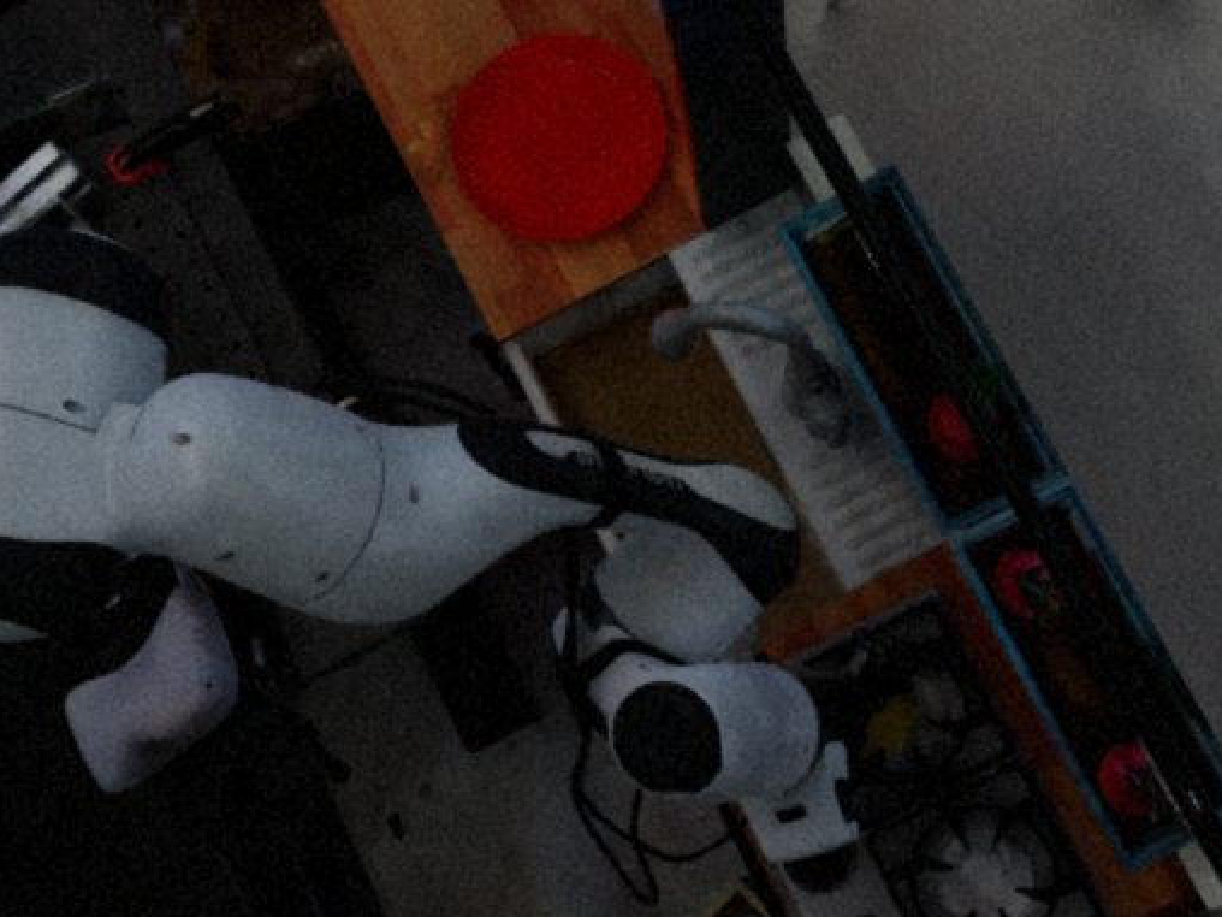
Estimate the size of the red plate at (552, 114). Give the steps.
Actual size ≈ 18.2 cm
Opposite edges: (482, 214), (634, 61)
Apparent size = √((634 − 482)² + (214 − 61)²) = 216 px
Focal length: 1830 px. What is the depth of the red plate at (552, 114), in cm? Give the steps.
Depth = focal length × actual size ÷ apparent size = 1830 × 18.2 ÷ 216 = 154.2 cm
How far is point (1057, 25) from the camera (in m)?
2.128
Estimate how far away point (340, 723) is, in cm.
207.1
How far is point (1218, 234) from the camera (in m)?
2.072
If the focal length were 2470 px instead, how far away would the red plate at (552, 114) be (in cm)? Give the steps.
Depth = focal length × actual size ÷ apparent size = 2470 × 18.2 ÷ 216 = 208.1 cm
